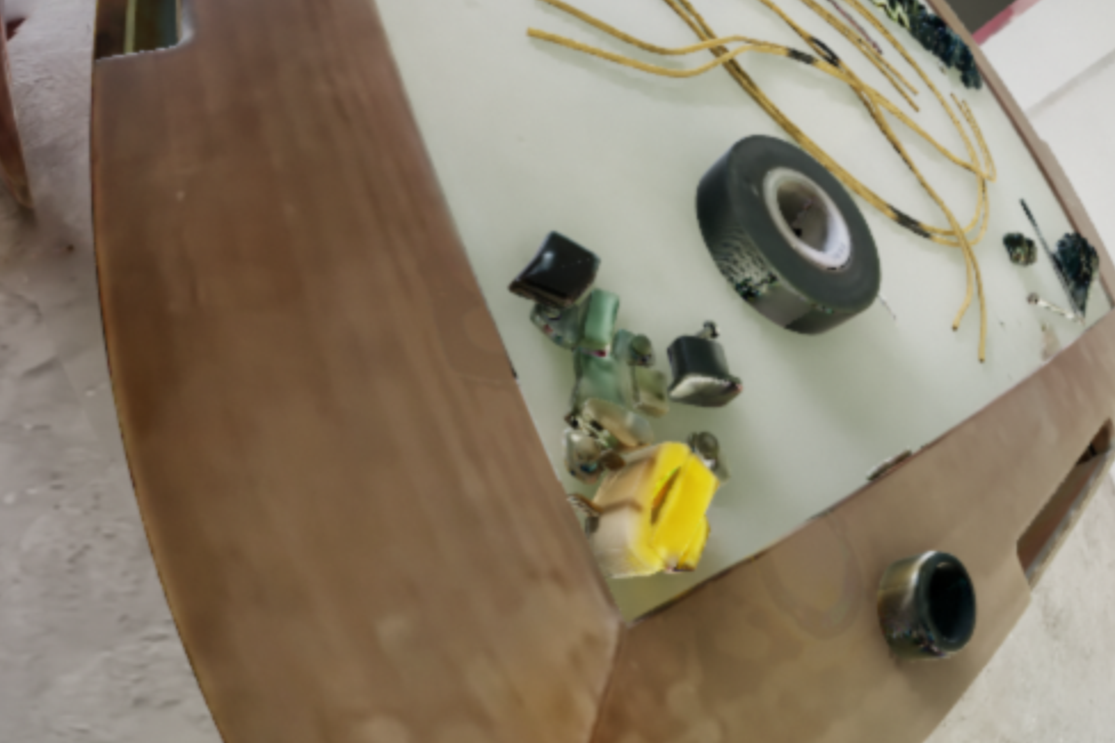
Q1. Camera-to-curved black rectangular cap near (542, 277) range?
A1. The curved black rectangular cap near (542, 277) sits about 6.3 in away.

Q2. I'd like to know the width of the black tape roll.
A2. Just about 2.8 in.

